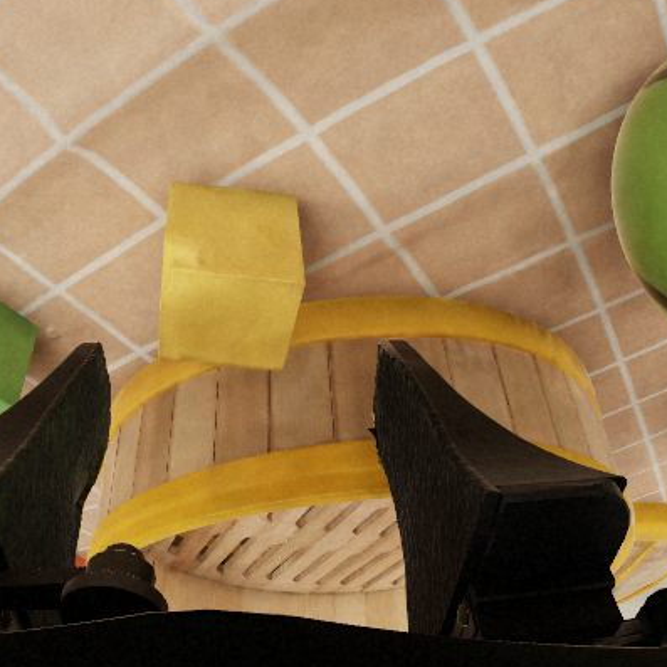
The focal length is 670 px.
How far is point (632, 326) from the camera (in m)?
0.22
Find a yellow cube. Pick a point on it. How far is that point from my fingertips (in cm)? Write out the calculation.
Where the fingertips would meet: at (242, 386), depth ≈ 15.1 cm
Yellow cube: at (215, 320), depth ≈ 16.5 cm
Forward = object depth - fingertip depth = 16.5 - 15.1 = 1.4 cm
Right of the fingertips ≈ -0.7 cm
Down from the fingertips ≈ -1.5 cm
Distance = sqrt(forward^2 + right^2 + down^2) = sqrt(1.4^2 + (-0.7)^2 + (-1.5)^2) = 2.2 cm
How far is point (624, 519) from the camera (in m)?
0.08
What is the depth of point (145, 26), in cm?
13.8
